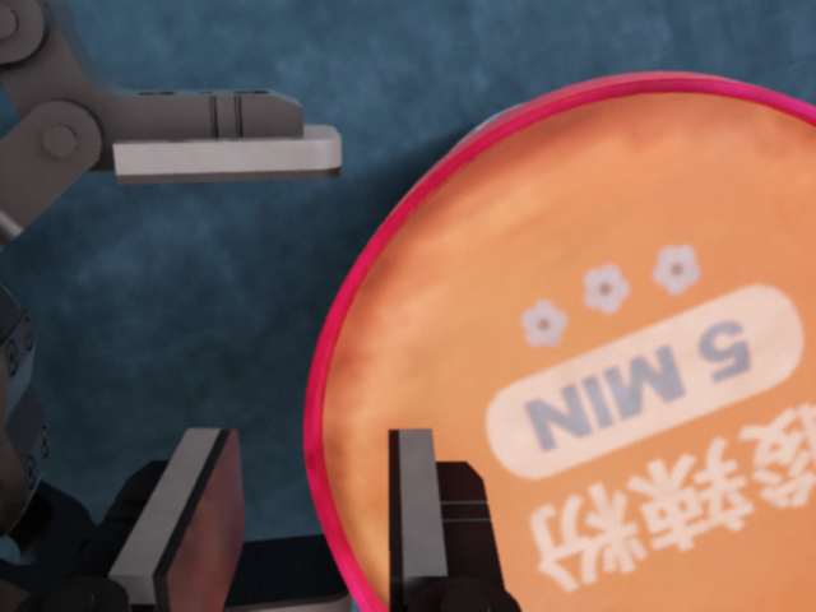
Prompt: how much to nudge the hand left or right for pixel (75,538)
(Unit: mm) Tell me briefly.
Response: Approximately 54 millimeters to the left.

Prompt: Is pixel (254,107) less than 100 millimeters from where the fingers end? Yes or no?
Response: Yes

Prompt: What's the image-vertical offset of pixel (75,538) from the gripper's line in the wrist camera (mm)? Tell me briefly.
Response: Around 34 millimeters down, I think.

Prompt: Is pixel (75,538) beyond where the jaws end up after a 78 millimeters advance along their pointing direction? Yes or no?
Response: No

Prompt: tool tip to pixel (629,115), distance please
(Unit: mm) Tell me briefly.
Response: About 75 millimeters from pixel (629,115).

